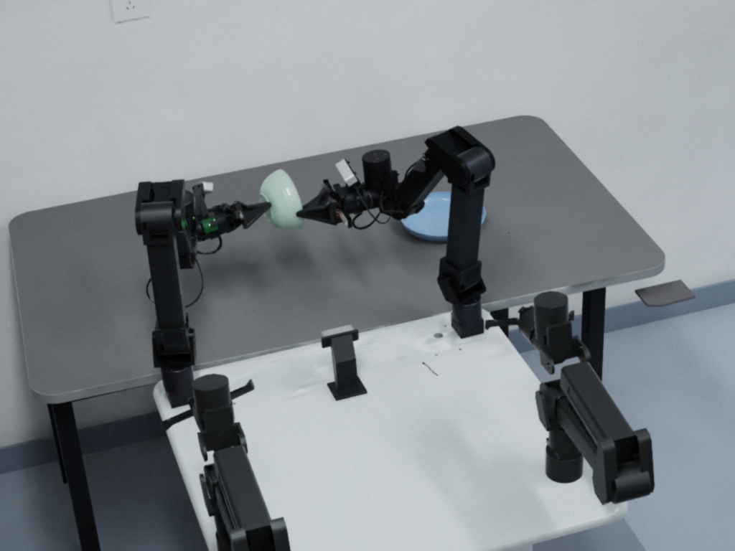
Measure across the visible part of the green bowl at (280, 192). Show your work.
True size ≈ 12.6 cm
Opposite edges: (271, 173), (289, 230)
Size in the image = √((289 − 271)² + (230 − 173)²) = 60 px
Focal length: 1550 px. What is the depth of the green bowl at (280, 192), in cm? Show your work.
Depth = focal length × true size / size in the image = 1550 × 12.6 / 60 = 325.5 cm
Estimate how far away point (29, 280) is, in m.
3.469
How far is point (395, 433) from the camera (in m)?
2.940
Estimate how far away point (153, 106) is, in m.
3.683
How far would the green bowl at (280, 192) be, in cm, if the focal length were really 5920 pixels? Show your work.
Depth = focal length × true size / size in the image = 5920 × 12.6 / 60 = 1243.2 cm
